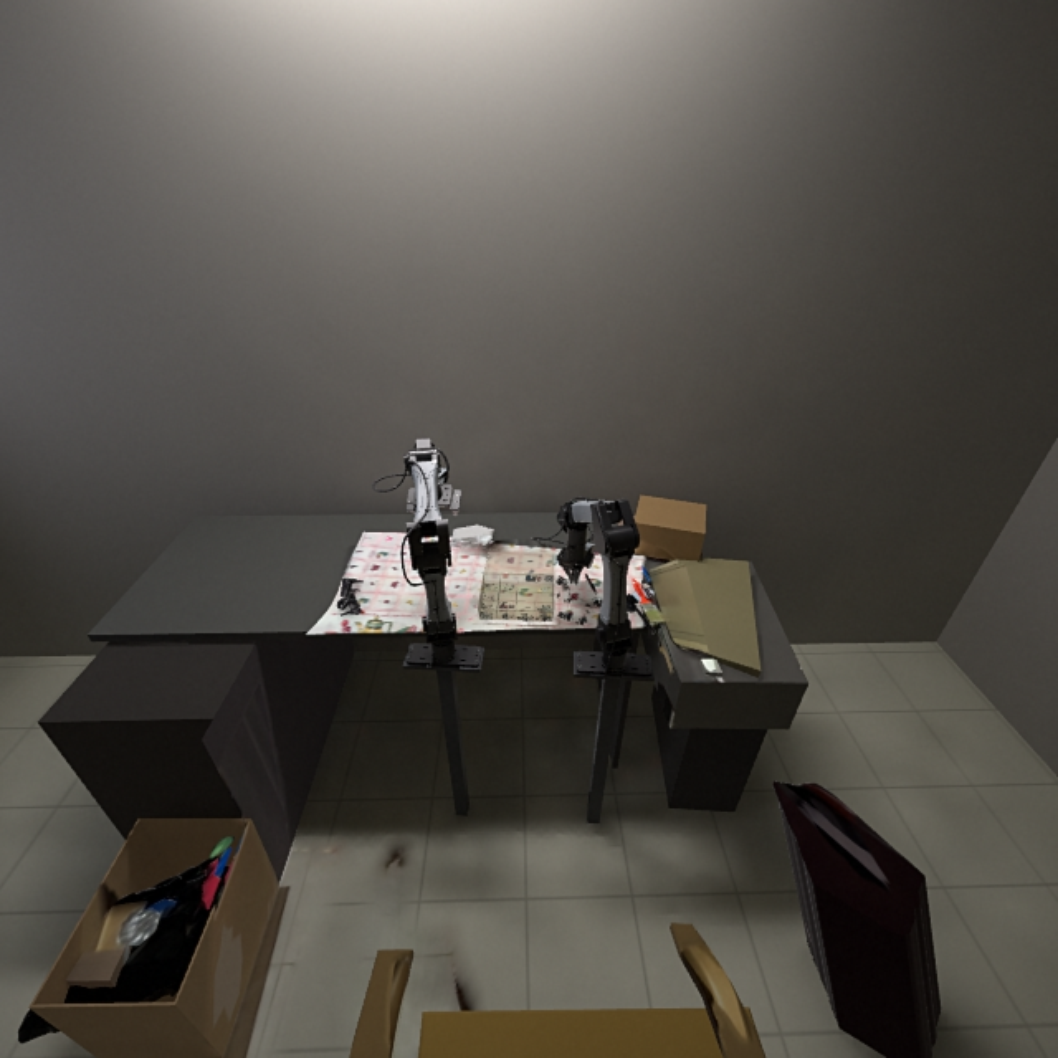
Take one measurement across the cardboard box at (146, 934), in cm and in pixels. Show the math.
Actual size ≈ 45.9 cm
Edge pixels: (82, 913), (251, 969)
Apparent size = √((251 - 82)² + (969 - 913)²) = 178 px
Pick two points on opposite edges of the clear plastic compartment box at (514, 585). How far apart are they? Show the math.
Actual size ≈ 22.6 cm
Edge pixels: (481, 585), (553, 585)
Apparent size = 553 - 481 = 72 px
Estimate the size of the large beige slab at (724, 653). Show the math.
Actual size ≈ 53.3 cm
Edge pixels: (724, 560), (724, 729)
Apparent size = 729 - 560 = 169 px
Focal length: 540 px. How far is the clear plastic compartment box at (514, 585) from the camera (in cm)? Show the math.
Depth = focal length · actual size / apparent size = 540 · 22.6 / 72 = 169.5 cm
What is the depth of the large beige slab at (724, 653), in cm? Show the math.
Depth = focal length · actual size / apparent size = 540 · 53.3 / 169 = 170.3 cm
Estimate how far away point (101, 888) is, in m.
1.334
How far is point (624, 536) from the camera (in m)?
1.260
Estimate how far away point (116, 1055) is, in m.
1.332
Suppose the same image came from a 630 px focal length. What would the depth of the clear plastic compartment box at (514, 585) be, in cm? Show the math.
Depth = focal length · actual size / apparent size = 630 · 22.6 / 72 = 197.8 cm
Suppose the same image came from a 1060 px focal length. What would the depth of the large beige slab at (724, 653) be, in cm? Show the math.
Depth = focal length · actual size / apparent size = 1060 · 53.3 / 169 = 334.3 cm
